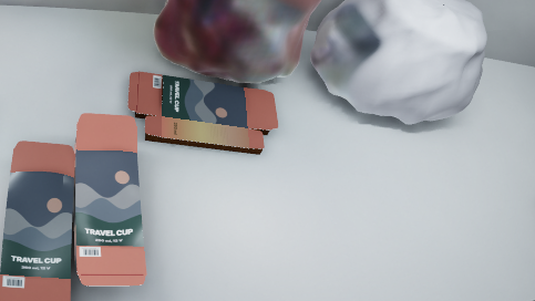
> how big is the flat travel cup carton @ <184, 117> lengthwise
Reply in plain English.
My estimate is 332 millimeters.
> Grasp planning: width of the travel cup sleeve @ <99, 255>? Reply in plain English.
Looks like 118 millimeters.
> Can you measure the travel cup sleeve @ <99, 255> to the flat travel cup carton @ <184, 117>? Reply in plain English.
About 375 millimeters.
